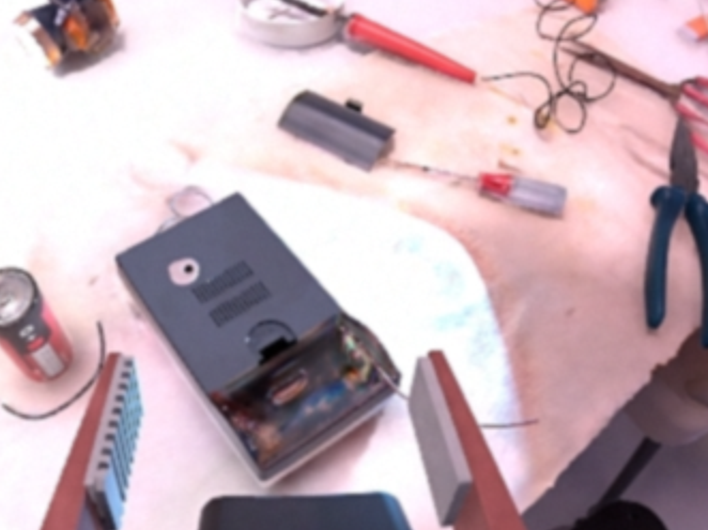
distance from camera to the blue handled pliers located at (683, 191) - 35.2 cm
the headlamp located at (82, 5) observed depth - 36.3 cm
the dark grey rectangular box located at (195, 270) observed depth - 26.4 cm
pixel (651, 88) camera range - 43.7 cm
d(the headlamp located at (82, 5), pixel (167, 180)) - 16.3 cm
